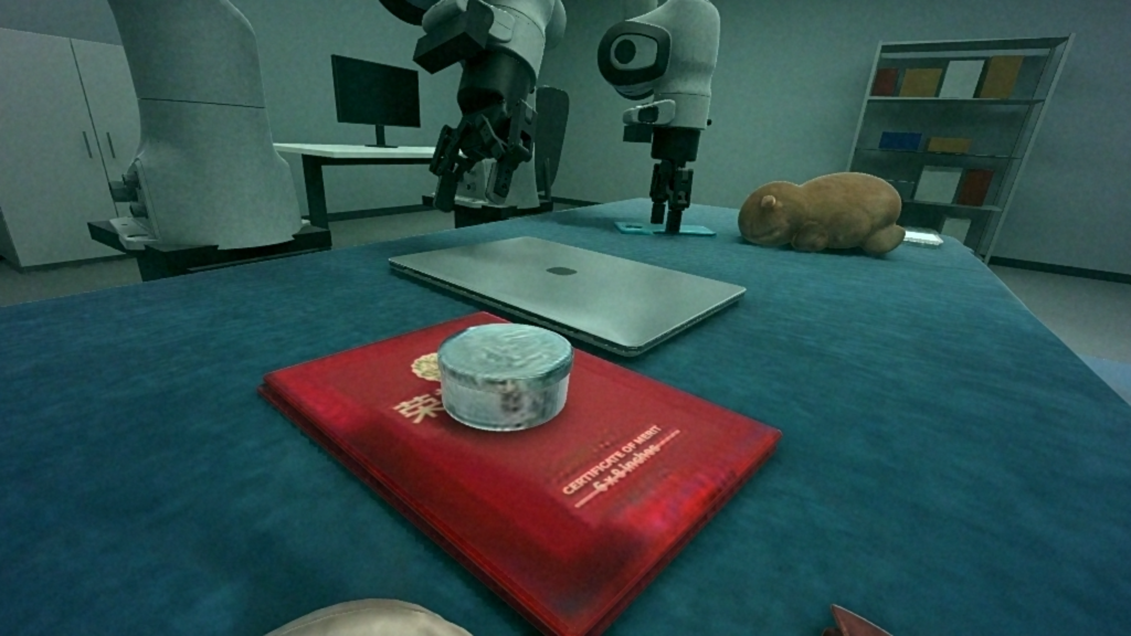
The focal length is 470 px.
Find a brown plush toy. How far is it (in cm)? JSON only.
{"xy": [867, 207], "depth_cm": 69.0}
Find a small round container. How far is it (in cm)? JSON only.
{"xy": [522, 411], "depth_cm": 21.8}
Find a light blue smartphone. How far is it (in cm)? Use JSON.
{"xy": [636, 228], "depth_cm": 78.8}
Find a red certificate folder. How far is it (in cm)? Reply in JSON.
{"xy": [511, 504], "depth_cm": 17.8}
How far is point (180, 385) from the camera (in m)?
0.262
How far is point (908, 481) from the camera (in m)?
0.222
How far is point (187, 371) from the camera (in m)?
0.277
